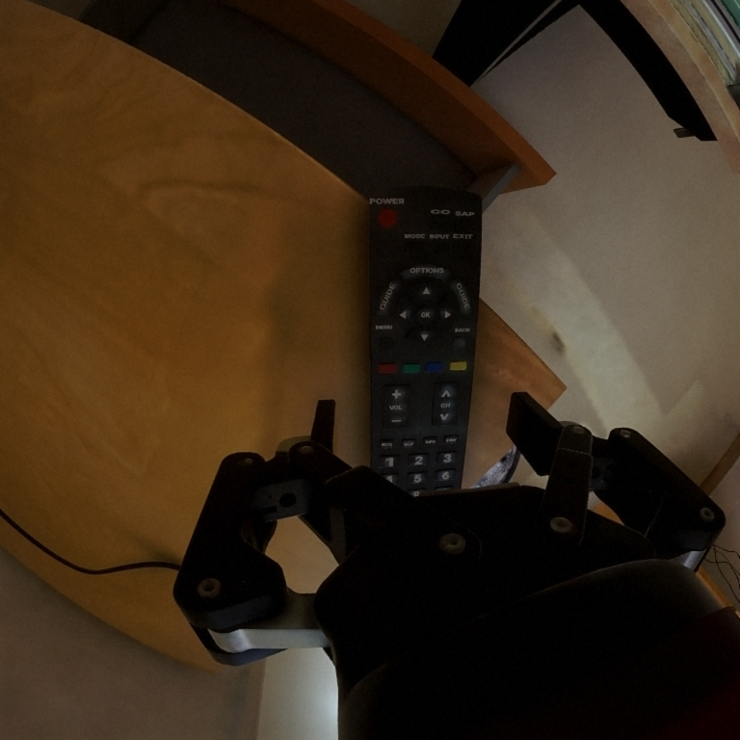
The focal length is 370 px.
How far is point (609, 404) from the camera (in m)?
1.093
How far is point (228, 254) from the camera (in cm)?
16.2
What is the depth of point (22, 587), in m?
0.237
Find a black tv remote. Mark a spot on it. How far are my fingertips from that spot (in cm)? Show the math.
Where the fingertips would meet: at (422, 405), depth: about 17.0 cm
Black tv remote: at (427, 301), depth: about 15.1 cm
Ahead = object depth - fingertip depth = 15.1 - 17.0 = -1.9 cm
Right of the fingertips: about 0.0 cm
Down from the fingertips: about -4.5 cm
Total distance = sqrt(ahead^2 + right^2 + down^2) = sqrt((-1.9)^2 + 0.0^2 + (-4.5)^2) = 4.9 cm
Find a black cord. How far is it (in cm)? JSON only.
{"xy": [169, 565], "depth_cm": 22.5}
